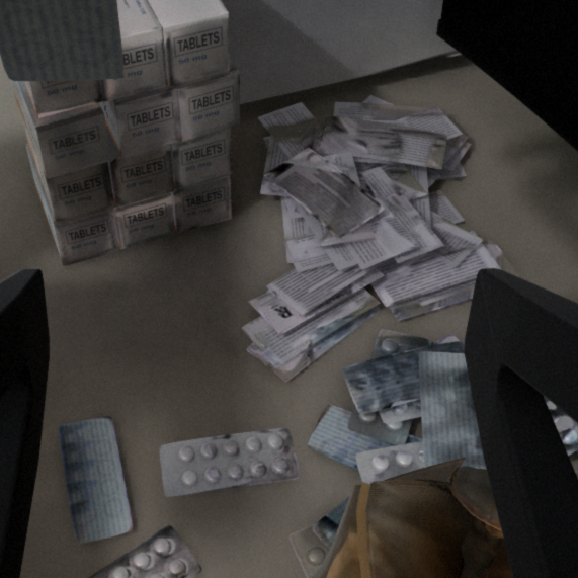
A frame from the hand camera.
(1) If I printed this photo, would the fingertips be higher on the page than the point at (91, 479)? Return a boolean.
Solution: True
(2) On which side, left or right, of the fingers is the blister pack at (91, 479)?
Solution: Left
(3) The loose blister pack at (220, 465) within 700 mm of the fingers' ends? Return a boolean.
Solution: True
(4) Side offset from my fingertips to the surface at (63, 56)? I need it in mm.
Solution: Left by 47 mm
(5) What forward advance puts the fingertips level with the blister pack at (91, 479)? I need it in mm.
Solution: 291 mm
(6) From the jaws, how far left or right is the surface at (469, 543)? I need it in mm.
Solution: Right by 52 mm
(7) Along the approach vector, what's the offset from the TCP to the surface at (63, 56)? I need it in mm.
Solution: 156 mm
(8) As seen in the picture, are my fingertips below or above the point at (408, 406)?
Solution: Above
